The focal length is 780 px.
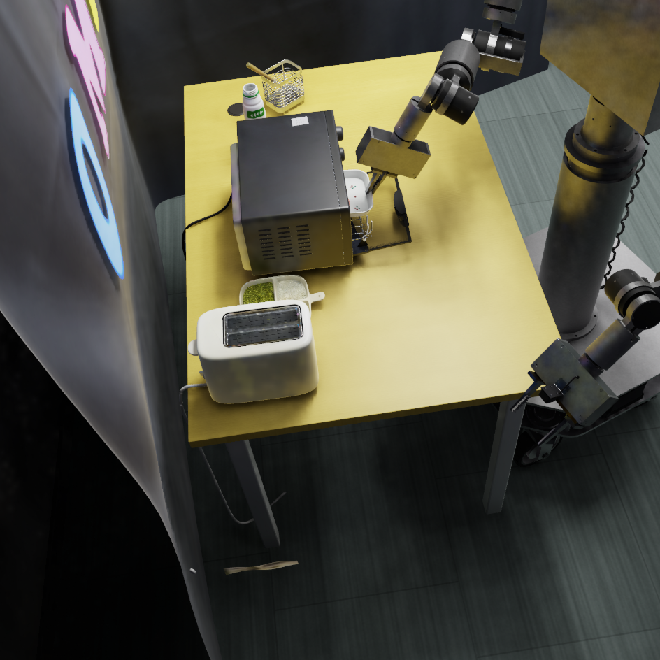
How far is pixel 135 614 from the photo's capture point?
211.2 cm

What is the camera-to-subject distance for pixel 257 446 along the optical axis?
239.0 cm

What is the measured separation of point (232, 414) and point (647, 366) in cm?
111.6

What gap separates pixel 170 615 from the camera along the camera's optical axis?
210.2cm

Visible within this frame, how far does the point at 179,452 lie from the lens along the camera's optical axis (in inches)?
86.73

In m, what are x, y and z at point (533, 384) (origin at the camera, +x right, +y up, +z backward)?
(0.379, -0.102, -1.447)

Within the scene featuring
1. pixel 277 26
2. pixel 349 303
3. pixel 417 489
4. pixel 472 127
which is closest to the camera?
pixel 349 303

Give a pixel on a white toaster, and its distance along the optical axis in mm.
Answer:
(247,356), 1465 mm

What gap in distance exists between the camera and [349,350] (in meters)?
1.658

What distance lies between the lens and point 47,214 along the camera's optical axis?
3.319ft

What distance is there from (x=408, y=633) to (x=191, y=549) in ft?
1.980

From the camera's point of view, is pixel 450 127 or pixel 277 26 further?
pixel 277 26

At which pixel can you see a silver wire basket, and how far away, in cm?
(278, 106), 216.5 cm

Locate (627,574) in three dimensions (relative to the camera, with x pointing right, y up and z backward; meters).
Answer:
(0.791, -0.650, -2.070)

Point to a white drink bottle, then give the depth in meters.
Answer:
(254, 112), 1.946 meters

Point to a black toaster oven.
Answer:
(281, 167)

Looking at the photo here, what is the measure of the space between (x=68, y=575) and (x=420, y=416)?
1.112m

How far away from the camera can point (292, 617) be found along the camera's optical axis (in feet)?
6.804

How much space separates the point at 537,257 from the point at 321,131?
82.7 cm

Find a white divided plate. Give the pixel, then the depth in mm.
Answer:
(321, 296), 1722 mm

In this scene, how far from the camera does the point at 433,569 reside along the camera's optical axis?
2.120 m

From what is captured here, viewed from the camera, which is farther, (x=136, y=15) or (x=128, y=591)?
(x=136, y=15)
